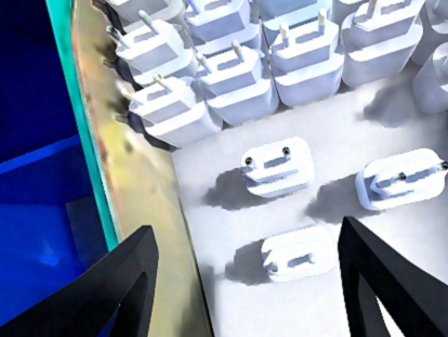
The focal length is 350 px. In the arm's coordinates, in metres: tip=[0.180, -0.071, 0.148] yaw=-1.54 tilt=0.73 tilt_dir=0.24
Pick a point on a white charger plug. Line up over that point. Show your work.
White charger plug: pixel (280, 165)
Going straight down, the gripper lands at: (284, 222)
Error right in the image ~ 0.005 m
Error up in the image ~ 0.031 m
Image right, in the arm's axes = (cos(yaw), sin(yaw)) = (cos(-1.54), sin(-1.54)) = (0.031, -1.000)
Image up, in the arm's axes = (-sin(yaw), cos(yaw)) = (1.000, 0.031)
Move = error right * image right + error up * image up = 0.005 * (0.031, -1.000) + 0.031 * (1.000, 0.031) = (0.031, -0.004) m
Goal = tip + move = (0.180, -0.071) + (0.031, -0.004) = (0.211, -0.075) m
Length of the move = sqrt(0.031**2 + (-0.004)**2) = 0.031 m
Already lined up (within 0.02 m)? 0.031 >= 0.02, so no
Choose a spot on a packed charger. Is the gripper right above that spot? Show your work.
Packed charger: pixel (228, 85)
Going straight down, the gripper lands at: (284, 222)
Error right in the image ~ -0.025 m
Error up in the image ~ 0.077 m
Image right, in the arm's axes = (cos(yaw), sin(yaw)) = (cos(-1.54), sin(-1.54)) = (0.031, -1.000)
Image up, in the arm's axes = (-sin(yaw), cos(yaw)) = (1.000, 0.031)
Move = error right * image right + error up * image up = -0.025 * (0.031, -1.000) + 0.077 * (1.000, 0.031) = (0.076, 0.027) m
Goal = tip + move = (0.180, -0.071) + (0.076, 0.027) = (0.256, -0.044) m
Length of the move = sqrt(0.076**2 + 0.027**2) = 0.081 m
Lined up (within 0.02 m)? 0.081 >= 0.02, so no
